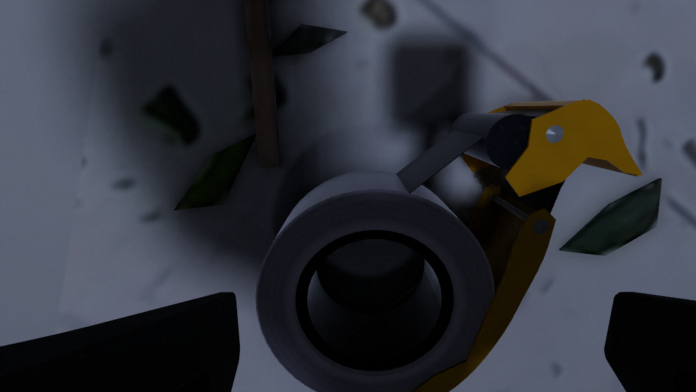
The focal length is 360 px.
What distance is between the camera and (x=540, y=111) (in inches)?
6.11

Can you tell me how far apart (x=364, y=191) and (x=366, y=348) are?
0.086 meters

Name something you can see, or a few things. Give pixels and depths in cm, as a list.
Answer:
- cardboard offcut (272, 141): 19.4 cm
- dark green scrap (209, 186): 20.1 cm
- yellow tape dispenser (470, 306): 16.4 cm

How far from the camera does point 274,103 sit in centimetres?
19.0

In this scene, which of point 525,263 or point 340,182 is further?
point 340,182

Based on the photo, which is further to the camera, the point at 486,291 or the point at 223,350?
the point at 486,291

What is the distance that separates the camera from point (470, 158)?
20.2cm

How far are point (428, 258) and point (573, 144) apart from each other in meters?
0.074

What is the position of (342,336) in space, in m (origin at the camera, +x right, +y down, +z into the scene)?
(-0.003, 0.073, 0.188)

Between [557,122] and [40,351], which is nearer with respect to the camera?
[40,351]

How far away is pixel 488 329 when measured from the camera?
6.48 inches

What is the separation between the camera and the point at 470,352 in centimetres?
16.8

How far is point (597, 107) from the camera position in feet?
0.453

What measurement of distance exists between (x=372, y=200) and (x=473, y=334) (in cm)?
8.0

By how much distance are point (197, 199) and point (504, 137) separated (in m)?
0.160

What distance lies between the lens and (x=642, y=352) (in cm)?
6.2

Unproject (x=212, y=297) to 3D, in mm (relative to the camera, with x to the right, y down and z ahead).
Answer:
(-23, 17, 61)

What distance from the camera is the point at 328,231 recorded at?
157mm
